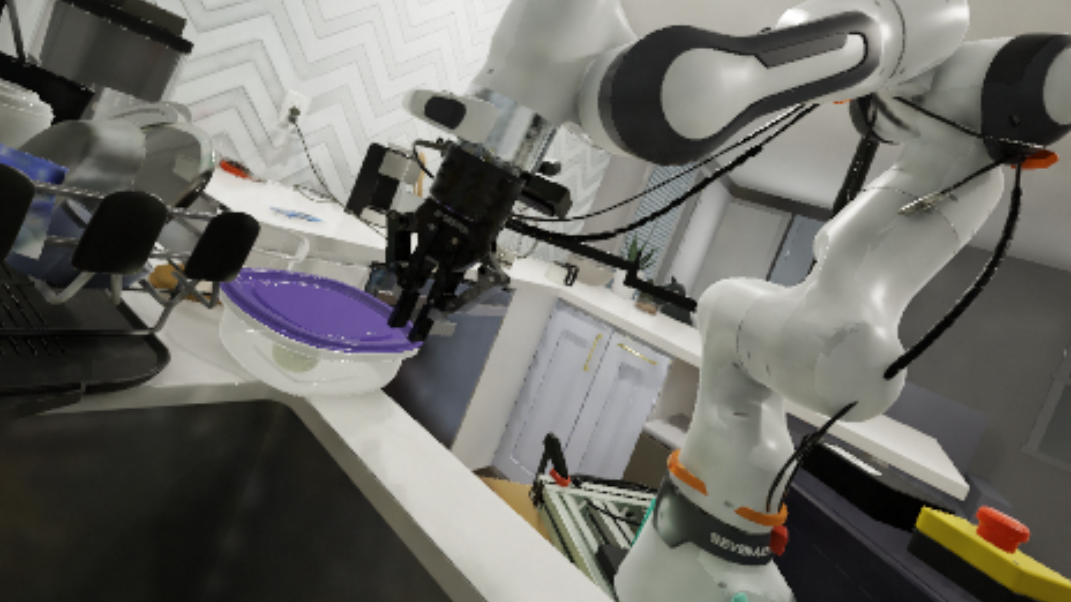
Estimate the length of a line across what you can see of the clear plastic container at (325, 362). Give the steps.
Physical size ≈ 15.4 cm
Opposite edges: (219, 330), (389, 382)
Size in the image = √((389 - 219)² + (382 - 330)²) = 178 px
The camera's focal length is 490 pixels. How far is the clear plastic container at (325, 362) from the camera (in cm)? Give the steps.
Distance from the camera = focal length · physical size / size in the image = 490 · 15.4 / 178 = 42.4 cm
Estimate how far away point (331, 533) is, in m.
0.369
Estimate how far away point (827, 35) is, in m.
0.382
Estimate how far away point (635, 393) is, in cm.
172.6
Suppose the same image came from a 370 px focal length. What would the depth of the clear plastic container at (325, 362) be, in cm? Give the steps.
Distance from the camera = focal length · physical size / size in the image = 370 · 15.4 / 178 = 32.0 cm
